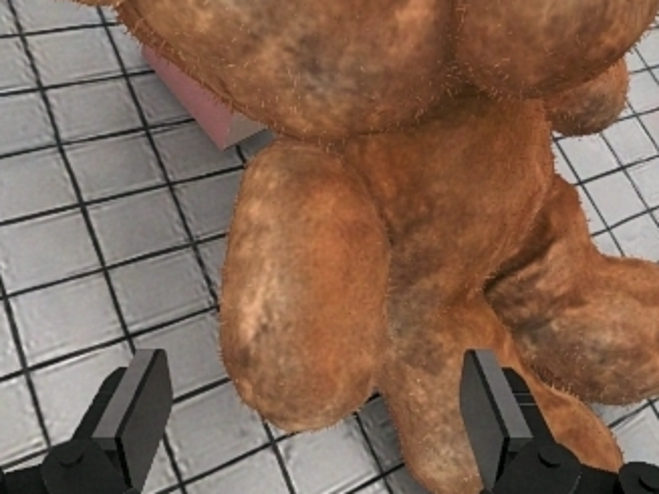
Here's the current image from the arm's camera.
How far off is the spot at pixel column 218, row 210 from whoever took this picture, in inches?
12.5 inches
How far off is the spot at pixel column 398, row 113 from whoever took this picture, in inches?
7.4 inches
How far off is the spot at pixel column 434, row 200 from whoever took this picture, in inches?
8.1 inches
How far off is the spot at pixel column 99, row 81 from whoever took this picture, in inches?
12.9 inches
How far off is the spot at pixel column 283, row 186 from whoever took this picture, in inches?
7.7 inches
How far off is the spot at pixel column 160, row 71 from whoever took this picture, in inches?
13.2 inches
